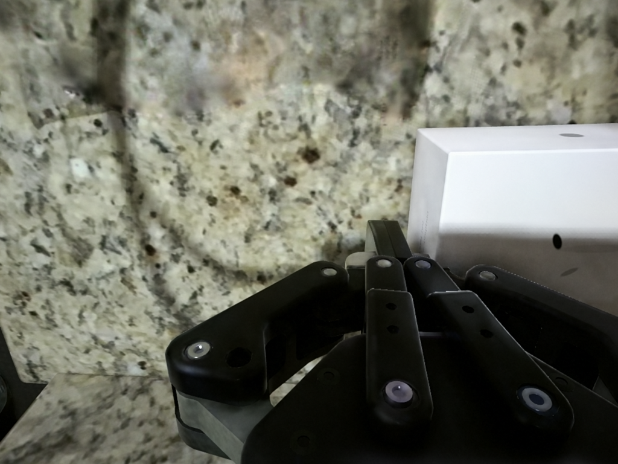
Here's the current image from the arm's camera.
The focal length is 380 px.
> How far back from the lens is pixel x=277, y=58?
Estimated at 5.9 in.
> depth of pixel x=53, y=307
Around 7.9 in.
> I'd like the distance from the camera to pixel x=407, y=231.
Its depth is about 7.0 in.
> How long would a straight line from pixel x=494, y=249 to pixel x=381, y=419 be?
roughly 3.4 in
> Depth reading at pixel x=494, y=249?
Maybe 5.1 in.
